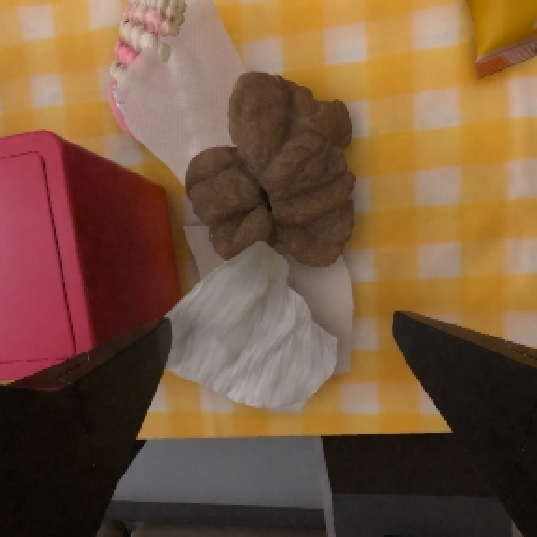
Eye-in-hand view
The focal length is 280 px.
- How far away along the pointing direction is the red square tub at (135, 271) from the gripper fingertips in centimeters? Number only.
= 6.5
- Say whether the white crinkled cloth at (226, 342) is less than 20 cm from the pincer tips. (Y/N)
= Y
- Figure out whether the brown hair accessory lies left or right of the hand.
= right
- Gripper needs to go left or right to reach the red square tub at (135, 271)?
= left
